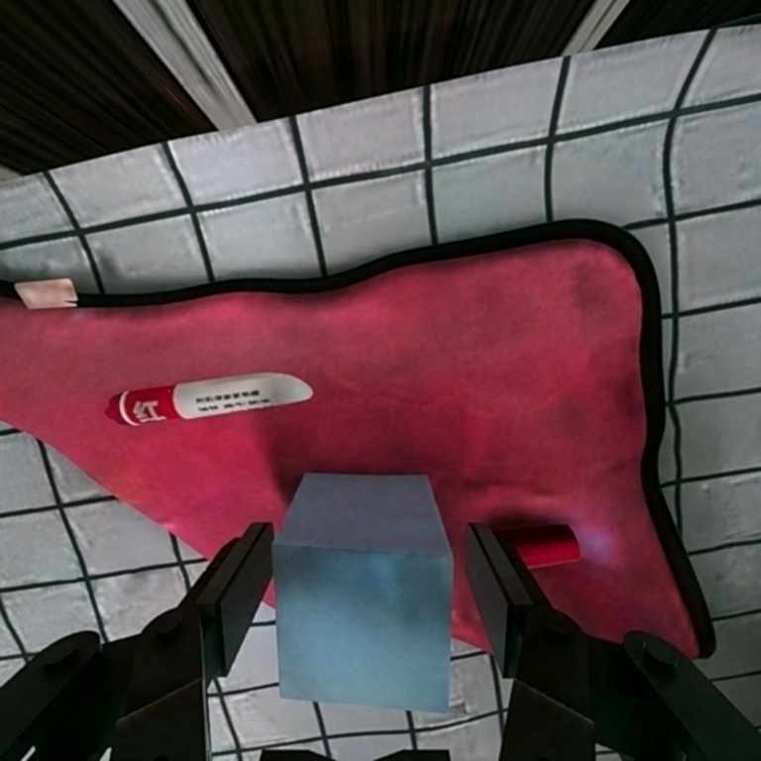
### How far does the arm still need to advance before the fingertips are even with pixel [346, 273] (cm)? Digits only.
1.3

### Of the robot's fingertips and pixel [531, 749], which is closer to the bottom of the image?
pixel [531, 749]

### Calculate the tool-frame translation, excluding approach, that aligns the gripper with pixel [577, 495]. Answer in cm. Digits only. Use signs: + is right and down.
[8.8, -1.0]

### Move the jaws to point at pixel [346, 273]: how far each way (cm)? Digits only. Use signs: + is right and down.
[-0.9, -10.0]

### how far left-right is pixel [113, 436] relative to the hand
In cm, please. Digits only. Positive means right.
-10.4

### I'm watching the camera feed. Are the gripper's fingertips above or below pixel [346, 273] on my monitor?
below

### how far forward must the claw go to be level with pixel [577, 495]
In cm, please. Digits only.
1.5

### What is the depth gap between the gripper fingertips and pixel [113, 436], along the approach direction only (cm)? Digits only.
1.3

